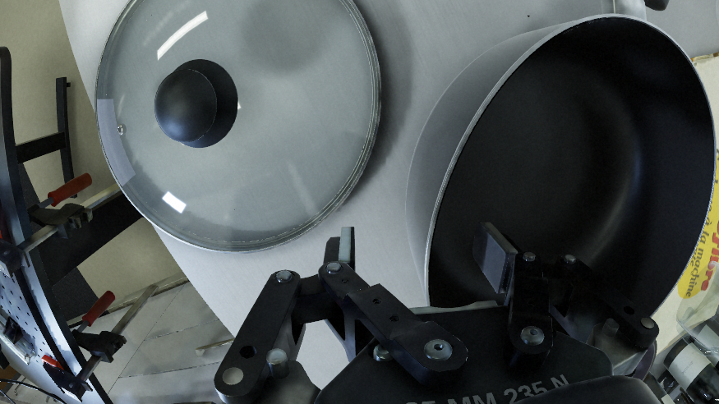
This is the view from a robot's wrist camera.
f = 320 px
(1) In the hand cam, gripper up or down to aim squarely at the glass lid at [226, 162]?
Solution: up
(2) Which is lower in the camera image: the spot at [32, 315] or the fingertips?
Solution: the spot at [32, 315]
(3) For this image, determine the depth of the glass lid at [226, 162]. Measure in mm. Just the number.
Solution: 203
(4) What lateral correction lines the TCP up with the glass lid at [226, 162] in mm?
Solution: 120 left
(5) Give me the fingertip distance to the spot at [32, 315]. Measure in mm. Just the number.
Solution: 447
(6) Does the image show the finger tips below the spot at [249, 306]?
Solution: no
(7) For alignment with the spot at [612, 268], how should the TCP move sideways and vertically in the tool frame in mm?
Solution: 214 right / 65 down
